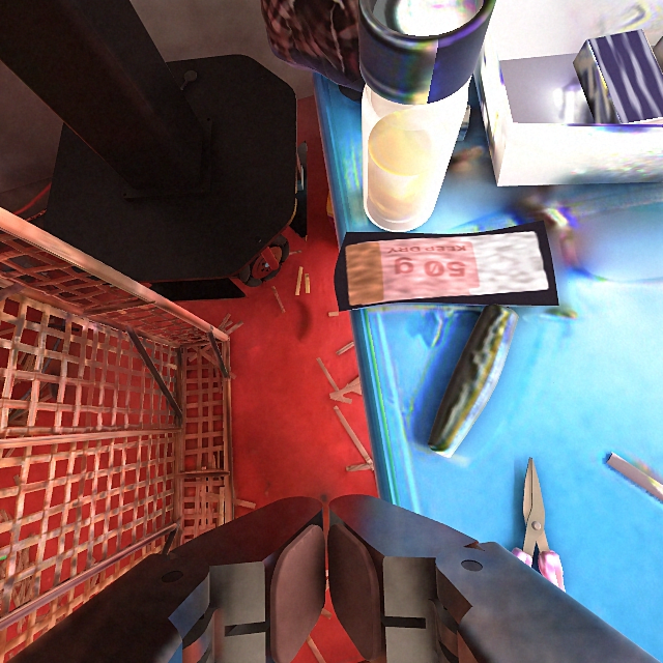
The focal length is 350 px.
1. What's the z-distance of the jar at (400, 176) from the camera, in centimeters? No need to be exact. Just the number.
29
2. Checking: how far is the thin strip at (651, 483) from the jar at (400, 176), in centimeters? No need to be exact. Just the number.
34
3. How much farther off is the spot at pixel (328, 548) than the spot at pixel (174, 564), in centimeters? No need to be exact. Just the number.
3
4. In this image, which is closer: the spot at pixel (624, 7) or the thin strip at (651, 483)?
thin strip at (651, 483)
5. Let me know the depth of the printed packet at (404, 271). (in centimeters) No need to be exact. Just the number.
33
